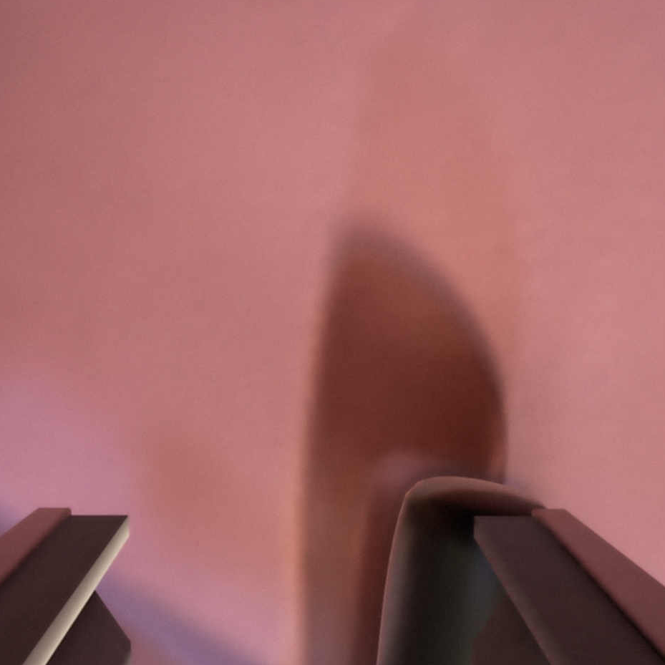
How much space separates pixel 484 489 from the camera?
166 millimetres

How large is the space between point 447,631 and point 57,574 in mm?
85

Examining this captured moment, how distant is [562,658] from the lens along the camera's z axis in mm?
71

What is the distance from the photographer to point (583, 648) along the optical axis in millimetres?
72

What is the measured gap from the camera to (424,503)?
0.16m

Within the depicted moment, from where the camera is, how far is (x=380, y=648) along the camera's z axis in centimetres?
16.5

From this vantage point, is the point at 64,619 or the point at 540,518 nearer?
the point at 64,619

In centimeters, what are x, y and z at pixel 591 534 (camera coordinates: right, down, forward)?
(3.0, 2.3, 9.9)

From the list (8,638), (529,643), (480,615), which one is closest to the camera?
(8,638)

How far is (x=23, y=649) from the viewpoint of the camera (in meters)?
0.07

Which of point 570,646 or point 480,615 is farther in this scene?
point 480,615

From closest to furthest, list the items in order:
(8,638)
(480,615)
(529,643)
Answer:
(8,638), (529,643), (480,615)

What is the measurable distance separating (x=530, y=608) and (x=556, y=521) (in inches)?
0.95

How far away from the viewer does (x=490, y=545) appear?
0.325 feet

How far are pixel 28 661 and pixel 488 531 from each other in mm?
55

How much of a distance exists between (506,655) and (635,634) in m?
0.03

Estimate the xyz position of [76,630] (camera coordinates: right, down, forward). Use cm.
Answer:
(-2.9, 3.4, 9.8)

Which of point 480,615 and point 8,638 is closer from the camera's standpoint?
point 8,638

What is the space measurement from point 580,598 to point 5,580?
0.06 m

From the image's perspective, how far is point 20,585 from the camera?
8.4cm

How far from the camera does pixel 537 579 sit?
0.09m

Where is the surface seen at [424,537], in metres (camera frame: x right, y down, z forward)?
(0.016, 0.037, 0.155)
